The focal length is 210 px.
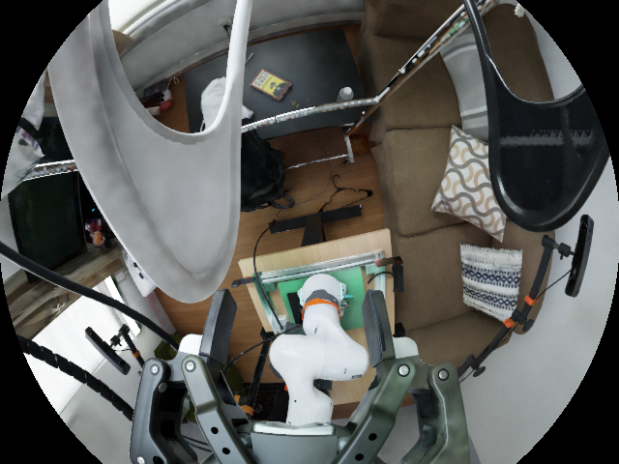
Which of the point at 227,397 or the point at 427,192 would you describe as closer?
the point at 227,397

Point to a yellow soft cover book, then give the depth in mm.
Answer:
[278,84], 845 mm

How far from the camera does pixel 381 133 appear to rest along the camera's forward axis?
1102mm

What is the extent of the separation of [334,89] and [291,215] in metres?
0.90

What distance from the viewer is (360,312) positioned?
834mm

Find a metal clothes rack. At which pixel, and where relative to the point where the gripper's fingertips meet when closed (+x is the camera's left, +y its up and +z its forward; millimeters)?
(429, 45), offset (-185, 307, 79)

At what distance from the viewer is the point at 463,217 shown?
0.85m

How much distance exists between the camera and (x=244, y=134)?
2.652 feet

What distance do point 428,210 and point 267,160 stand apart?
2.978ft

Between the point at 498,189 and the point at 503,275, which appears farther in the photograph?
the point at 503,275

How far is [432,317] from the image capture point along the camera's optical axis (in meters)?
1.22

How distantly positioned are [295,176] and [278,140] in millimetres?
280

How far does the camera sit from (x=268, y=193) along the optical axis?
1315mm

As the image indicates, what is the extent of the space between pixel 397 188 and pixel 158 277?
110.9 cm

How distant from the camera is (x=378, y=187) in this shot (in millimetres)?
1432

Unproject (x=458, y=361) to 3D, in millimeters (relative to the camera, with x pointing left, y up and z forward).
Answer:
(-1036, -895, 1038)

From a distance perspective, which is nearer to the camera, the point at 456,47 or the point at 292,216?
the point at 456,47

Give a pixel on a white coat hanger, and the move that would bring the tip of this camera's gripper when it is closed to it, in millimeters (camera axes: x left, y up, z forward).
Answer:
[187, 195], offset (18, 38, -78)

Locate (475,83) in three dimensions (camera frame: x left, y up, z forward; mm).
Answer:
(-829, 742, 654)

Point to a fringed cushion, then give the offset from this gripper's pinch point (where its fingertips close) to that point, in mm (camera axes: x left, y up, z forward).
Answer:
(484, 280), offset (-983, -243, 781)

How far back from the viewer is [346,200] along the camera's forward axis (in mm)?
1472

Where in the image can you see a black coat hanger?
(536, 186)
